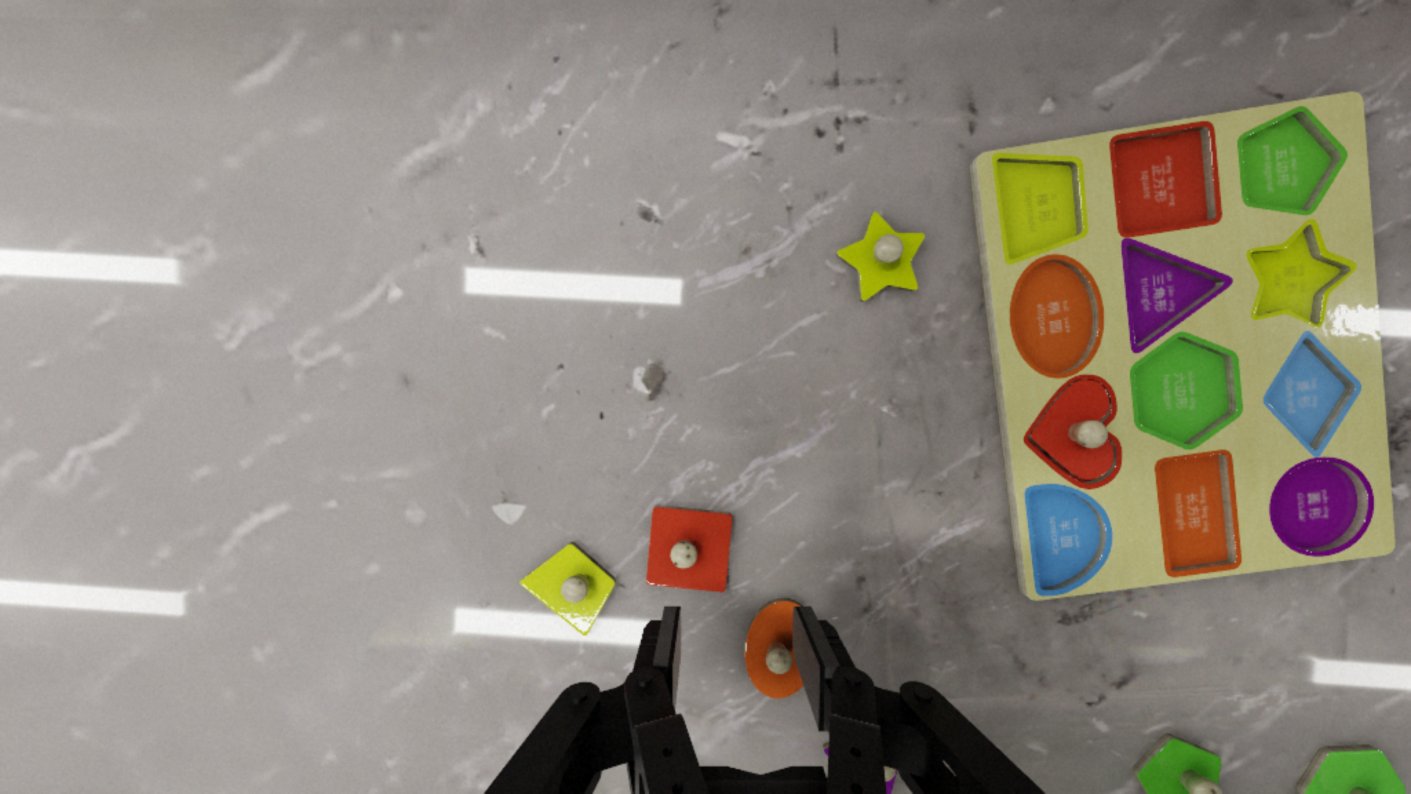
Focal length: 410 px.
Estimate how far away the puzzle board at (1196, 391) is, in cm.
20.3
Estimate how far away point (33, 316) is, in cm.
21.6
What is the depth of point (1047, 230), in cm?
20.0
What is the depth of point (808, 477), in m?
0.21
